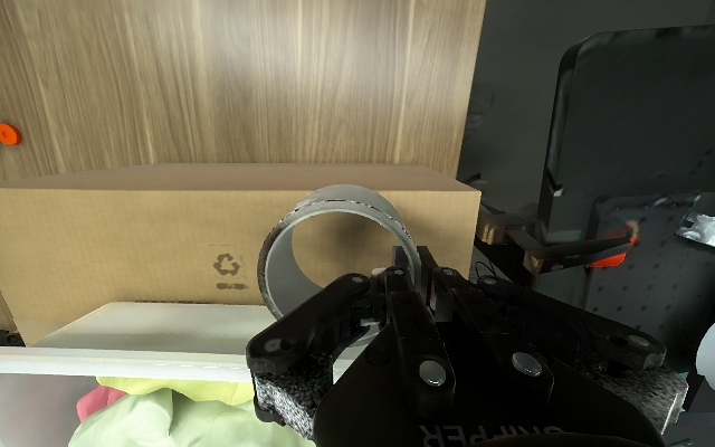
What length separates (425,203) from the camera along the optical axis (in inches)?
9.03

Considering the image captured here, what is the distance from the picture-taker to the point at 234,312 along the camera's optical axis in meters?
0.237

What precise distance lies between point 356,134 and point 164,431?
428mm

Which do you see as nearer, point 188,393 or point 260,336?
point 260,336

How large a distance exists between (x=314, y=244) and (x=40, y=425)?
259mm

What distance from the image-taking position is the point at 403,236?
0.133m

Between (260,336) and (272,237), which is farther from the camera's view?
(272,237)

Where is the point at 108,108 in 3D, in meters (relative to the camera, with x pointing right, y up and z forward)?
(-0.430, 0.198, 0.458)

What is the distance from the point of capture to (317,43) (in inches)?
16.55

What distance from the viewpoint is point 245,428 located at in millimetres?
187

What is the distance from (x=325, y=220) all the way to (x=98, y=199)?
0.204 meters

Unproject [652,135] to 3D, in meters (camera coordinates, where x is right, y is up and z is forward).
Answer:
(0.277, 0.082, 0.248)

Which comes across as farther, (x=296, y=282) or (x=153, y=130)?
(x=153, y=130)

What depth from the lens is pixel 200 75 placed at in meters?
0.439

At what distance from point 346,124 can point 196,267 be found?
0.324m

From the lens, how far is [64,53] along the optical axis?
1.422 feet

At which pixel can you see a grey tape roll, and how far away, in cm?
(292,288), 17.0 cm

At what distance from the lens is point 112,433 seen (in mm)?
175
